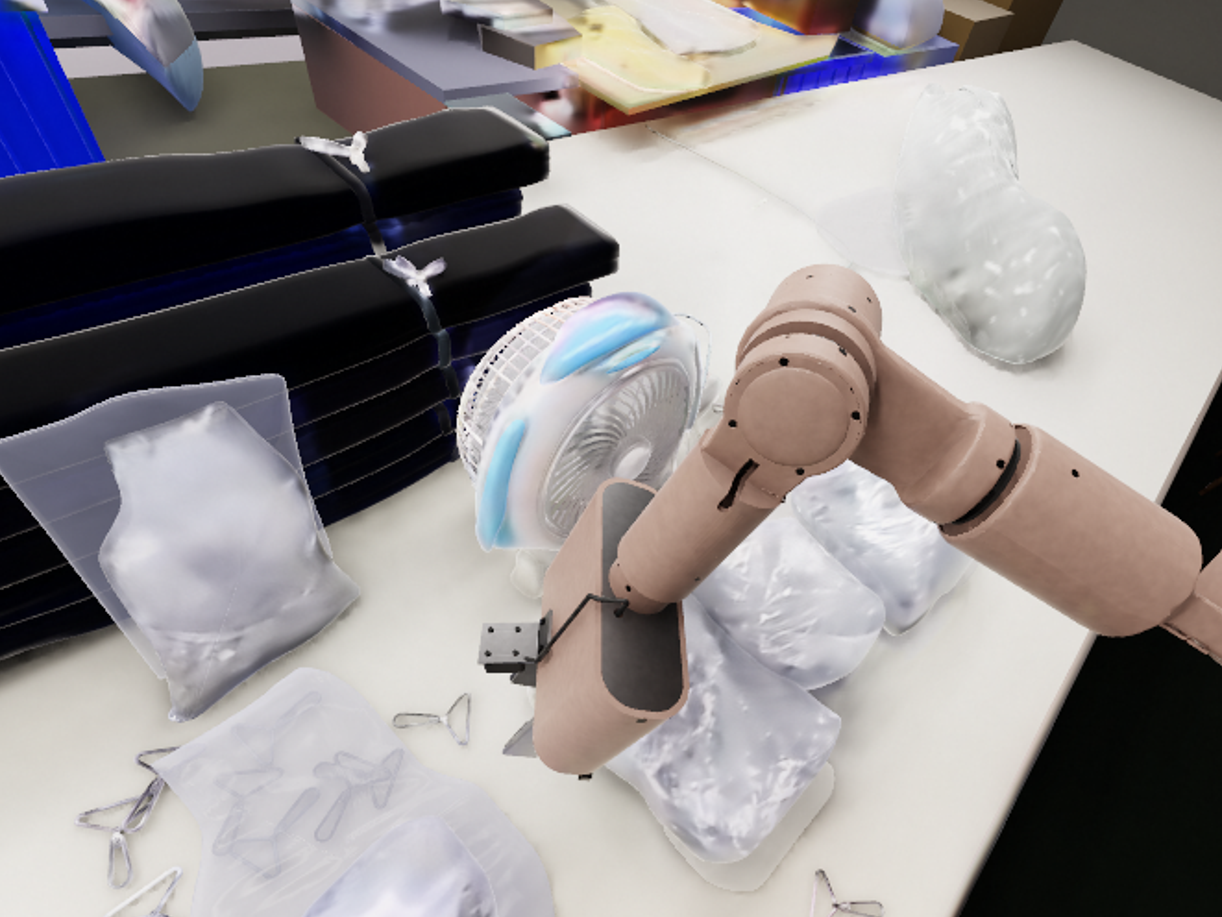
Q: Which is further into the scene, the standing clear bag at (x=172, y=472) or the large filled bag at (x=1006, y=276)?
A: the large filled bag
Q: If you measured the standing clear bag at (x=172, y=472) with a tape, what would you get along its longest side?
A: 238 mm
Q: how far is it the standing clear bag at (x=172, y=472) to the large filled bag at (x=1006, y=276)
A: 1159 mm
